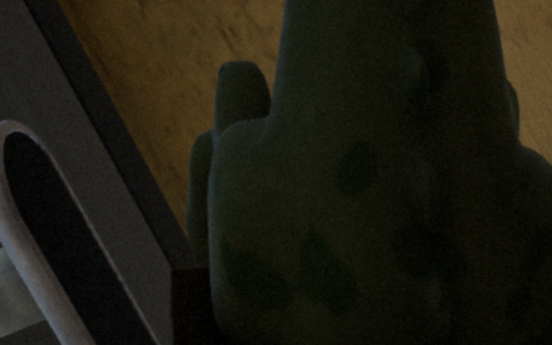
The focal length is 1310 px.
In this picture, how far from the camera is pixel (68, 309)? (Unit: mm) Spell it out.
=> One hundred ninety-three millimetres.
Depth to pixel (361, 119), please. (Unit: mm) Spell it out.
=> One hundred thirty-six millimetres.
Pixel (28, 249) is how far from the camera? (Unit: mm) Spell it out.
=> One hundred ninety millimetres.
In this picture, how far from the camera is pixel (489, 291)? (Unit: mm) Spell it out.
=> One hundred thirty-four millimetres.
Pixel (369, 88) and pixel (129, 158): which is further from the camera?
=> Pixel (129, 158).
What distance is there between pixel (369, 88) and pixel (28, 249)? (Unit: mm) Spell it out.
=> Seventy-two millimetres.
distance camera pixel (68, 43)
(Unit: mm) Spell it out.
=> Three hundred fifty-nine millimetres.
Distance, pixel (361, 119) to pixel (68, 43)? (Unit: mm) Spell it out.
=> Two hundred thirty-four millimetres.
